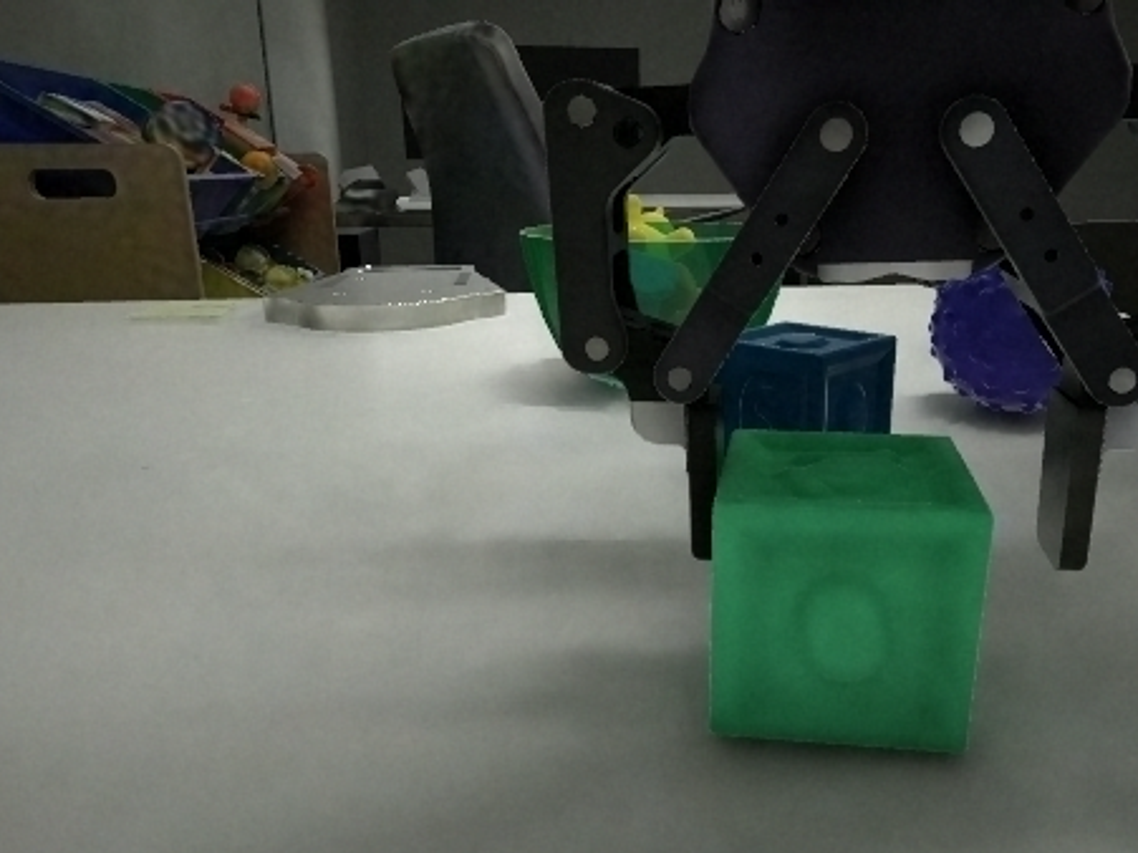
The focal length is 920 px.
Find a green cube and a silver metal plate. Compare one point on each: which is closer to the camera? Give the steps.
Green cube: pixel (821, 569), depth ≈ 18.5 cm
Silver metal plate: pixel (478, 296), depth ≈ 73.3 cm
Comparison: 18.5 < 73.3
Closer to the camera: green cube
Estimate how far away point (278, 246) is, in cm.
194.2
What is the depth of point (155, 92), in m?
1.66
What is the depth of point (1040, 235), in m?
0.17
